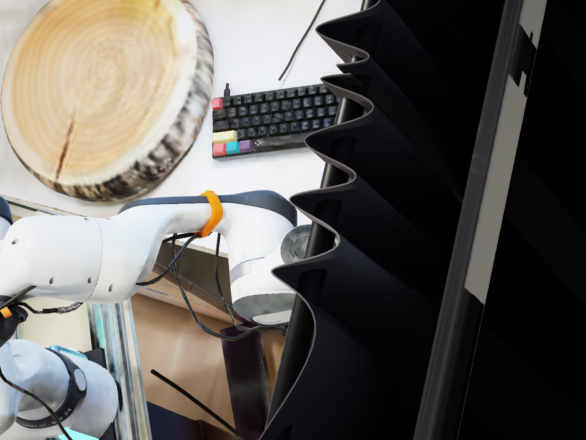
<question>The round wood slice near x=143, y=94 and point x=410, y=25: which is further from the camera? Reply in plain English.</question>
<answer>The round wood slice near x=143, y=94 is more distant.</answer>
<question>Point x=57, y=157 and point x=483, y=222: which is further from the camera? Reply in plain English.</question>
<answer>Point x=57, y=157 is more distant.</answer>
<question>Point x=321, y=117 and point x=539, y=23: which is further from the camera? Reply in plain English.</question>
<answer>Point x=321, y=117 is more distant.</answer>
<question>Point x=258, y=132 — depth? Reply in plain English.</question>
<answer>3.06 metres from the camera.</answer>
